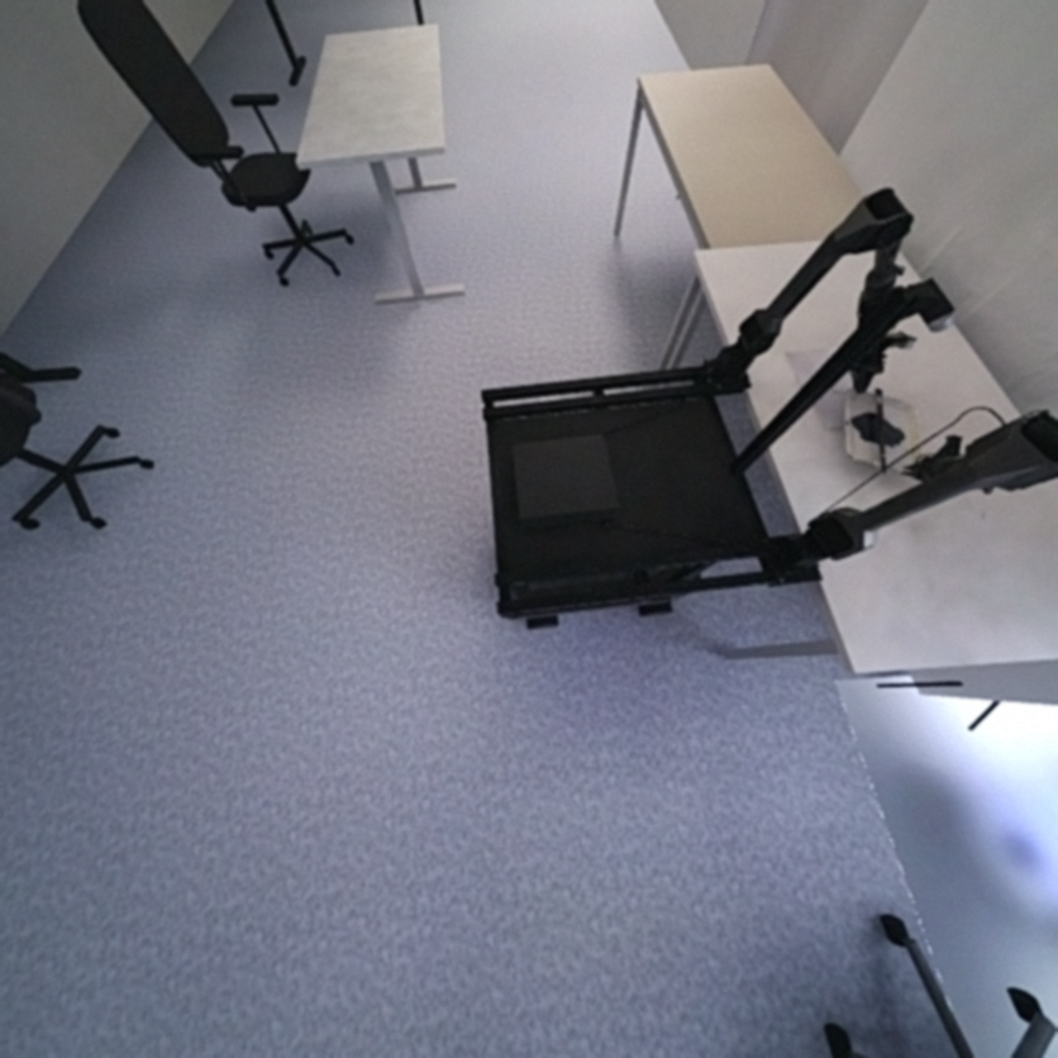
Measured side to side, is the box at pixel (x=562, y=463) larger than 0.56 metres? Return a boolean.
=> false
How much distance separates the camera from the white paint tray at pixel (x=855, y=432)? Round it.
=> around 0.97 metres
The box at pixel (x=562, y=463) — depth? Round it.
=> around 0.95 metres
